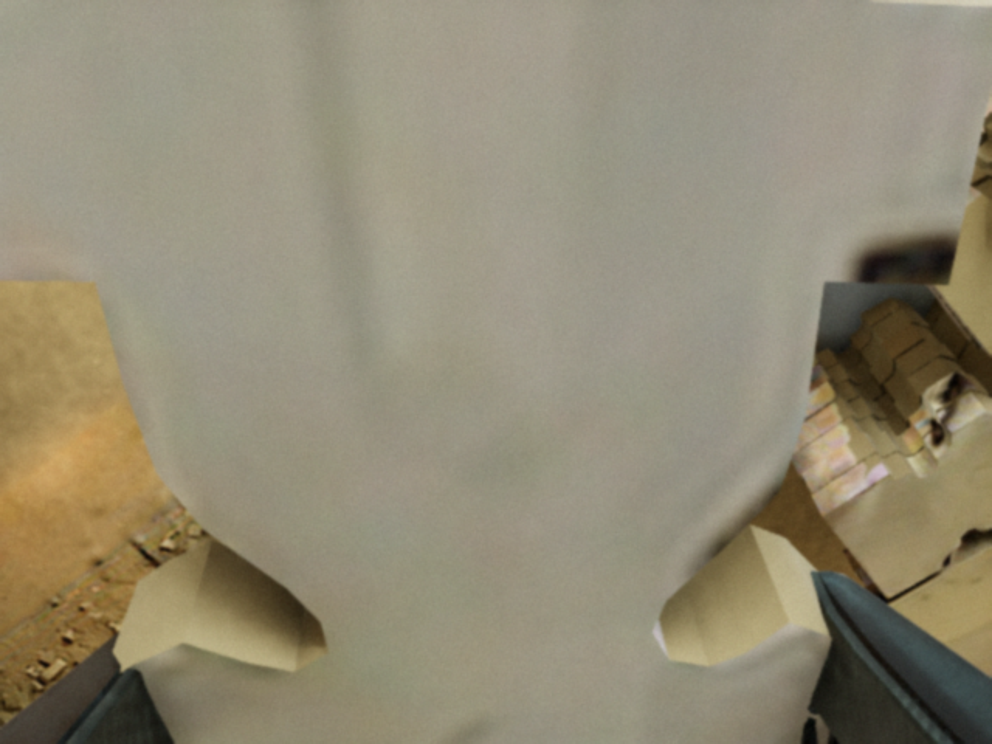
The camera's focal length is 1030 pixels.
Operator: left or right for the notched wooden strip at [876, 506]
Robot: right
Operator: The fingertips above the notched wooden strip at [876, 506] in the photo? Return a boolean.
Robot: false
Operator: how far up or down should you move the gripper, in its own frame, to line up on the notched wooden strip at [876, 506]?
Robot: 17.2 cm down
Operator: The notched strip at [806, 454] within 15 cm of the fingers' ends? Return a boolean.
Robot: false
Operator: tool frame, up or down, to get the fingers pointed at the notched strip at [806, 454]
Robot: down
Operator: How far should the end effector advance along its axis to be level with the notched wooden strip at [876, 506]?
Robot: around 23.9 cm
